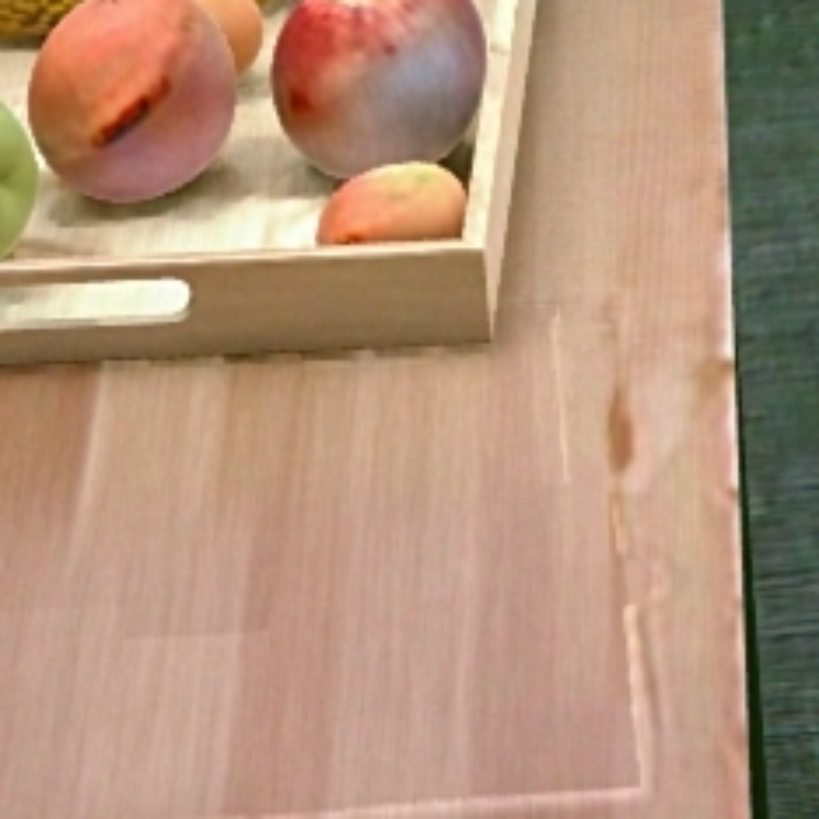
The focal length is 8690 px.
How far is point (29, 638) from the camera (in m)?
2.768
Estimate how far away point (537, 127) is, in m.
3.194
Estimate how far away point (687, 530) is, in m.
2.815
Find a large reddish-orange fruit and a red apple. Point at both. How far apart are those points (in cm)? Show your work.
Large reddish-orange fruit: pixel (124, 68), depth ≈ 309.3 cm
Red apple: pixel (358, 82), depth ≈ 309.1 cm
Gap in the image plane ≈ 8.4 cm
Depth gap = 309.3 - 309.1 = 0.2 cm
Total distance = √(gap in the image plane² + depth gap²) = √(8.4² + 0.2²) = 8.4 cm
